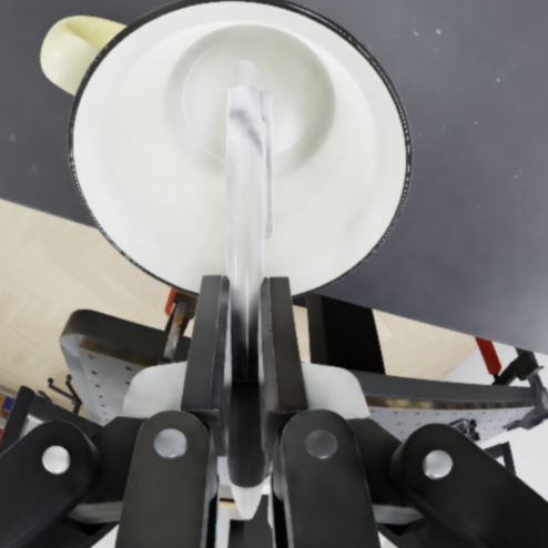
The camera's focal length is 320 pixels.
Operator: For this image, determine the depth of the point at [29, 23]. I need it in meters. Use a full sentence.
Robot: Seen from the camera, the point at [29, 23] lies at a depth of 0.094 meters.
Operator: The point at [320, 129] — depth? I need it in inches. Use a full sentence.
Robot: In this image, the depth of the point at [320, 129] is roughly 5.6 inches.
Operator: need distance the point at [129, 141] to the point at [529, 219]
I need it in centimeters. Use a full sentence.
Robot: The 3D distance between the point at [129, 141] and the point at [529, 219] comes to 25.8 centimeters.
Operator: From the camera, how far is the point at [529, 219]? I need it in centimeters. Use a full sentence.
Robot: Seen from the camera, the point at [529, 219] lies at a depth of 18.6 centimeters.
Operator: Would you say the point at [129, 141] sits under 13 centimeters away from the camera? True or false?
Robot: True.
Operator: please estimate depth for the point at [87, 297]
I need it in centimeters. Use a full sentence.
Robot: Measured from the camera, the point at [87, 297] is 141.1 centimeters away.
